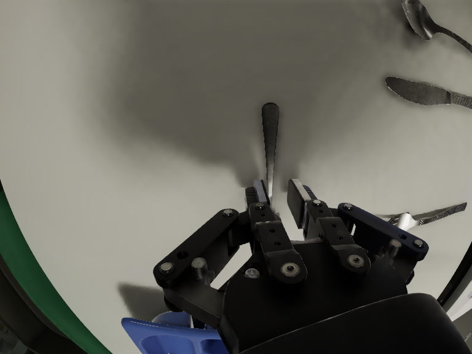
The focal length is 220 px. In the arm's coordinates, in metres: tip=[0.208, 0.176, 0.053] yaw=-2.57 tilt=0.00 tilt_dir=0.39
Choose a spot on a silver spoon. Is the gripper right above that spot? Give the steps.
Silver spoon: pixel (418, 15)
Going straight down, the gripper lands at: (273, 186)
Offset right in the image: about 0.141 m
Offset up in the image: about 0.165 m
Image right, in the arm's axes = (cos(yaw), sin(yaw)) = (cos(-2.57), sin(-2.57)) = (-0.841, -0.541)
Image up, in the arm's axes = (-sin(yaw), cos(yaw)) = (0.541, -0.841)
Move = offset right * image right + offset up * image up = 0.141 * (-0.841, -0.541) + 0.165 * (0.541, -0.841) = (-0.029, -0.215) m
Target = tip + move = (0.208, 0.176) + (-0.029, -0.215) = (0.179, -0.039) m
Distance to move = sqrt((-0.029)^2 + (-0.215)^2) = 0.217 m
Lined up (within 0.02 m)? 0.217 >= 0.02, so no
